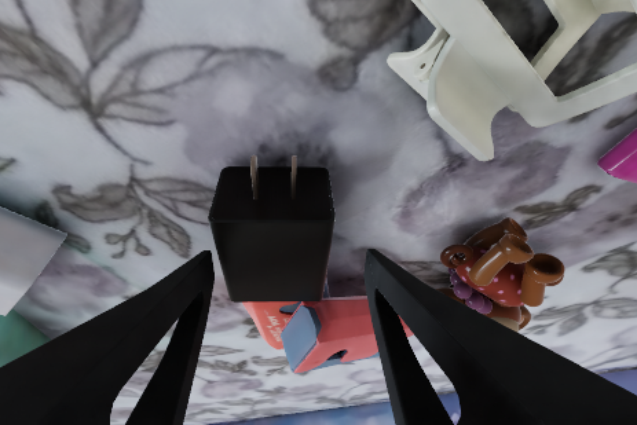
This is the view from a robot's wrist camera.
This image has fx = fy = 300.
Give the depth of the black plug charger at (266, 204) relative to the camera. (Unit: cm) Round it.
10cm

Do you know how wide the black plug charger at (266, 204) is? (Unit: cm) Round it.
4cm

